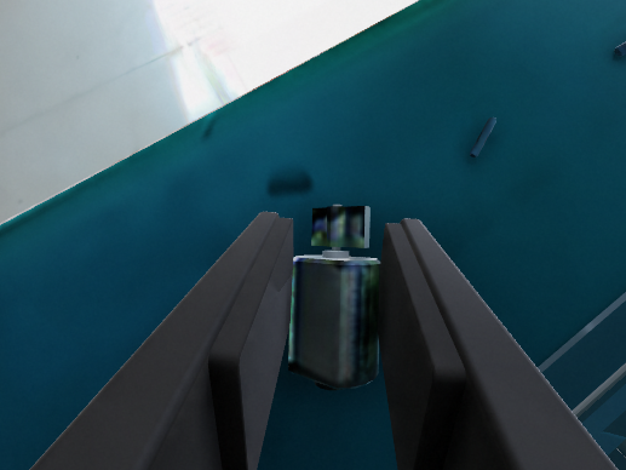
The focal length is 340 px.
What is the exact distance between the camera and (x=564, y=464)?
23 millimetres

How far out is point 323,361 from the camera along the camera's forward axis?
6.7 centimetres

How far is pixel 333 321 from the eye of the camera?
2.60 inches

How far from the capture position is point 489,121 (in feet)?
0.378

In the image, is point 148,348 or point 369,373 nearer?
point 148,348

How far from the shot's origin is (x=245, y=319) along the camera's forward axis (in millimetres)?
38

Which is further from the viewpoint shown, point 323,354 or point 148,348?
point 323,354

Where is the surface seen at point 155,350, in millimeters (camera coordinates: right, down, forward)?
(-15, 11, 32)

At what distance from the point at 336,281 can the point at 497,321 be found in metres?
0.033

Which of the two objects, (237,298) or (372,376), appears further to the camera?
(372,376)

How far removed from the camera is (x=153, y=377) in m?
0.029

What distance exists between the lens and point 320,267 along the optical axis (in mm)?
68

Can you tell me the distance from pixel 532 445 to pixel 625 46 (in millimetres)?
157

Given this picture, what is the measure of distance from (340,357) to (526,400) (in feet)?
0.135

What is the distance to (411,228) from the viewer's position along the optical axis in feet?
0.208

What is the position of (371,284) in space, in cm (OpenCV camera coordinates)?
(1.2, 1.0, 6.8)
